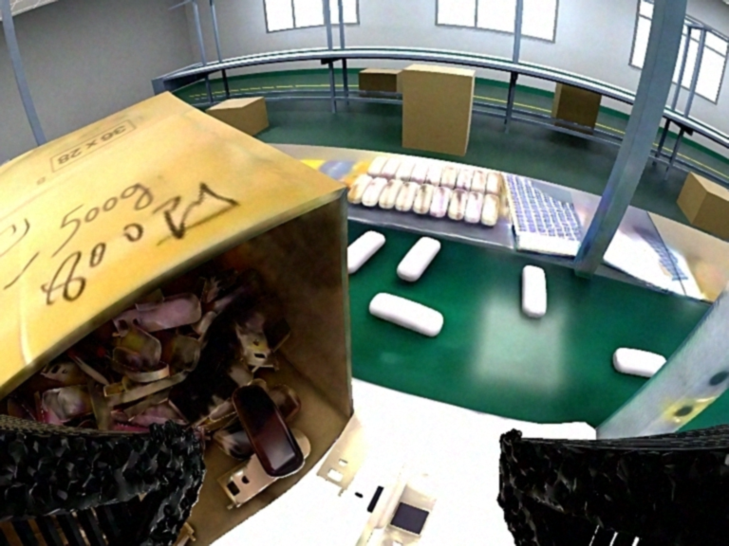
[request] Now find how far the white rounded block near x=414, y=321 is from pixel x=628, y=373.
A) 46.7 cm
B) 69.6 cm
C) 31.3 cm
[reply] C
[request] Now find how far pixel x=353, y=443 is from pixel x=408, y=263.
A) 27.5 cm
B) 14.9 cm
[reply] A
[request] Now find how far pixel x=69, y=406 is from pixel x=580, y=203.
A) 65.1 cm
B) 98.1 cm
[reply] B
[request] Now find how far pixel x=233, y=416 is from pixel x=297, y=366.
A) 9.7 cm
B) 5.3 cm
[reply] A
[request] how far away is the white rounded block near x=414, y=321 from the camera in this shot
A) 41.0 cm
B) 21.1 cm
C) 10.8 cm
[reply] A
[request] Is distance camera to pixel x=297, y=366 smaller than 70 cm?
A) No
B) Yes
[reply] B
